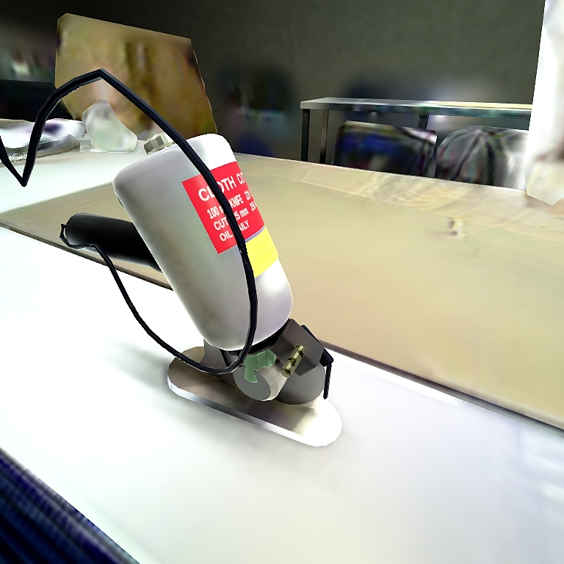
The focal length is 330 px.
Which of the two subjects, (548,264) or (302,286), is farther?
(548,264)

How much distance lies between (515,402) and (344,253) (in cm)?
32.2

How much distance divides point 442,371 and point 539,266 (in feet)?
1.11

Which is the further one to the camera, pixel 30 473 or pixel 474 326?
pixel 474 326

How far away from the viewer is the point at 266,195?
0.84m

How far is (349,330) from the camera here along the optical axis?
0.40 meters

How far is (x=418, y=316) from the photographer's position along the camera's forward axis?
423 mm

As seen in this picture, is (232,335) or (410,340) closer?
(232,335)

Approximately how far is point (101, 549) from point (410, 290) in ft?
1.40

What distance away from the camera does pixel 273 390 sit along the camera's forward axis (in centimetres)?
26.2

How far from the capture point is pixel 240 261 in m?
0.21

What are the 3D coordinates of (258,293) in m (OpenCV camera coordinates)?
(-0.015, 0.007, 0.216)

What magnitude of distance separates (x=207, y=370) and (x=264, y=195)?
26.45 inches

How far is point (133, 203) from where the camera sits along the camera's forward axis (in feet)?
0.63

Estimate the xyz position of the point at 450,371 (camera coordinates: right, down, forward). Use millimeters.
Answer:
(174, 92, 344)

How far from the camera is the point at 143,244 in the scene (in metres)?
0.25

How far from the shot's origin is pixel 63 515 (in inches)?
8.11

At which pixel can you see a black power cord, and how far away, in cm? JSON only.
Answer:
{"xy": [252, 309], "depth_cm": 16.7}
